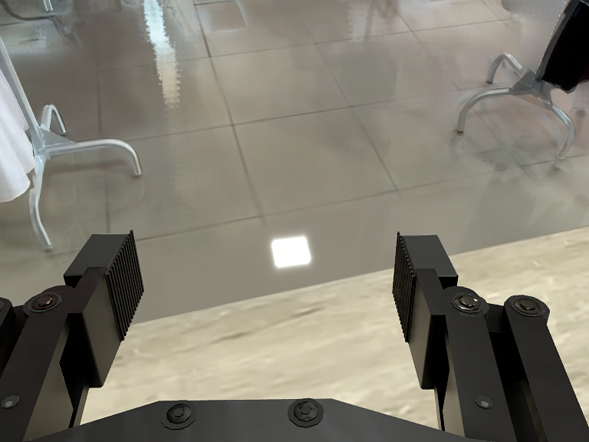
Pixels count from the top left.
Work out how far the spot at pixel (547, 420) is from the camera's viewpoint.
2.9 inches
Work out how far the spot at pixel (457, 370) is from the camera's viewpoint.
3.2 inches
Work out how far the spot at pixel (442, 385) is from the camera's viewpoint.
3.9 inches
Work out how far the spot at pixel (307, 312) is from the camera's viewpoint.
13.4 inches
